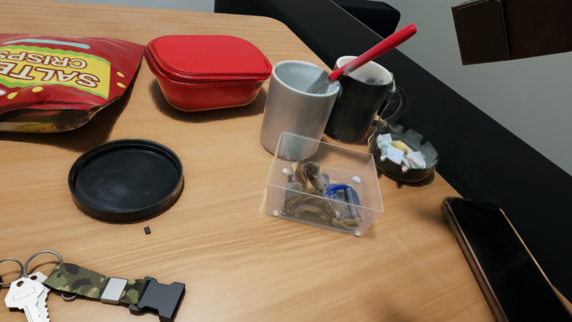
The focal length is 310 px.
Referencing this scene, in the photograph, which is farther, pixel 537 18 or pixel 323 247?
pixel 323 247

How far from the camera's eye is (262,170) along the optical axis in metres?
0.367

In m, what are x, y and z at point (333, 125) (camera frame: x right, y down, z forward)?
(0.065, -0.048, 0.431)

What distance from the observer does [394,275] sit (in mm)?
303

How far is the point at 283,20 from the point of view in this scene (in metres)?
0.890

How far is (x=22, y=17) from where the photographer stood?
19.63 inches

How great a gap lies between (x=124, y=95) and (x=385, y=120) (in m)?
0.360

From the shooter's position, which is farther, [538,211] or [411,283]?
[538,211]

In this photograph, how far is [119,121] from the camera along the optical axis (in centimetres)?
37.5

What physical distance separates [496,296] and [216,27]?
624 millimetres

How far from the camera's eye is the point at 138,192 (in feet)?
0.997

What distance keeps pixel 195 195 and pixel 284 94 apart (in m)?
0.140

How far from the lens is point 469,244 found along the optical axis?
34.0cm

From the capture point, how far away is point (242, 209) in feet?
1.051

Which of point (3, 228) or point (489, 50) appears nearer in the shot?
point (489, 50)

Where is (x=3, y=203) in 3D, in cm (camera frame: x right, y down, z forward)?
(-24.3, 3.7, 26.9)

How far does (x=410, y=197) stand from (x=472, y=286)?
4.55 inches
